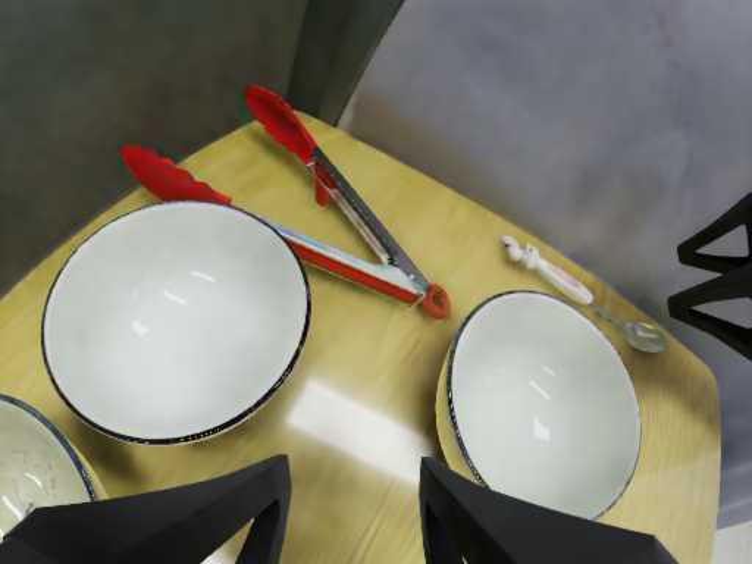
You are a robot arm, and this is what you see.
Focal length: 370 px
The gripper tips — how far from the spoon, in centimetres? 26.5 cm
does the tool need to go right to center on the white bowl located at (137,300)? No
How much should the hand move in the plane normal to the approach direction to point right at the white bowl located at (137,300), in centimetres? Left: 12.9 cm, up: 3.6 cm
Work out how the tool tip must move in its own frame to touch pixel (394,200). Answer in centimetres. Right: 2.2 cm, up: 10.2 cm, forward: 23.3 cm
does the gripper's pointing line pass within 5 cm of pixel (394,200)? No
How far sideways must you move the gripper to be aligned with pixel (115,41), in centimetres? Left: 14.0 cm
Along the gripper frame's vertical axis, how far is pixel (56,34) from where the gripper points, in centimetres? Up: 17.4 cm
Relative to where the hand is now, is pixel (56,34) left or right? Left
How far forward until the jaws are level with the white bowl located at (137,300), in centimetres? 8.8 cm
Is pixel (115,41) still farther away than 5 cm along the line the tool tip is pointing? Yes
